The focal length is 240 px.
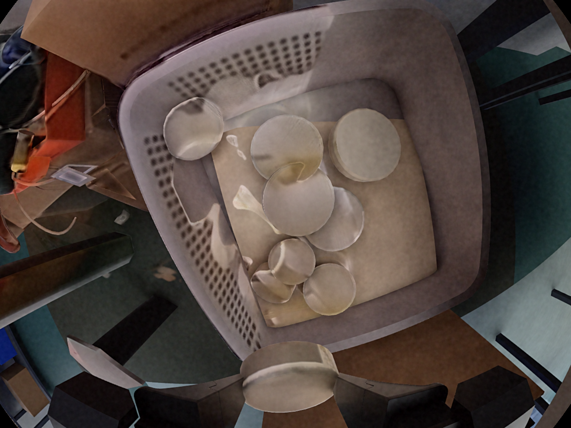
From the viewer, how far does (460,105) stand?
0.557 feet

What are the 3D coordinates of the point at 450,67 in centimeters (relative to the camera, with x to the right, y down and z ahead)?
(15.8, -14.0, 15.6)

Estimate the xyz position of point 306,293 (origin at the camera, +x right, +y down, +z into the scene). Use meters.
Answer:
(0.025, 0.096, 0.272)

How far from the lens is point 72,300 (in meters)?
0.767

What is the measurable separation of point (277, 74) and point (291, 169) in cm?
9.9

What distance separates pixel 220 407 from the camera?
7.7cm

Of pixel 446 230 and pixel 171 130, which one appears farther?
pixel 446 230

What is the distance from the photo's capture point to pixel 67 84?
171 millimetres

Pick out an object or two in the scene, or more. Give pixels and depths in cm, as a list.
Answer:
- small yellowish cylinder (23,160): 14.1 cm

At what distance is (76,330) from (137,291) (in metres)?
0.632

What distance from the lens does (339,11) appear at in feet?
0.453

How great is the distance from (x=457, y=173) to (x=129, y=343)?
76.5 centimetres

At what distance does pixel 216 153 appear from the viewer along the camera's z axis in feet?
0.902

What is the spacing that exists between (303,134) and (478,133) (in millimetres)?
178

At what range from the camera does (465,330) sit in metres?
0.228

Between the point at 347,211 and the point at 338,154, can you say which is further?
the point at 347,211

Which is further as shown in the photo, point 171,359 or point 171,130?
point 171,359

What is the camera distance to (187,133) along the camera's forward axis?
217 mm
